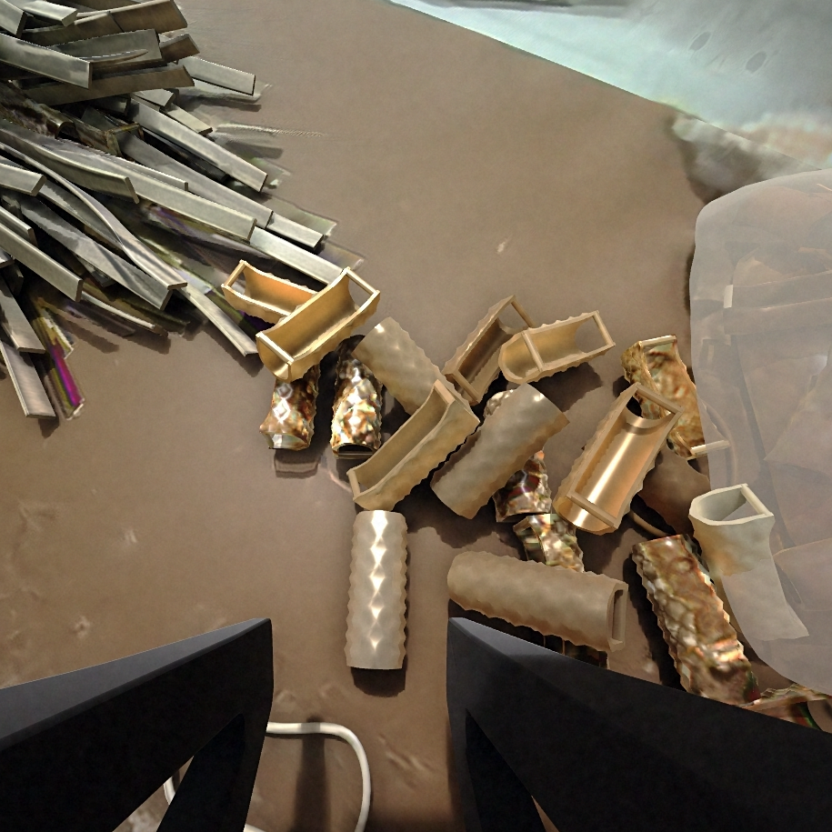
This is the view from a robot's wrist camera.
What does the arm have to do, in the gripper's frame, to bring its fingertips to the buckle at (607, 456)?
6.0 centimeters right, 2.9 centimeters up, 3.7 centimeters forward

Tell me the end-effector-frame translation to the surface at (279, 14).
4.8 centimeters left, 24.1 centimeters up, 17.2 centimeters forward

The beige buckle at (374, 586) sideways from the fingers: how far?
0.2 centimeters right

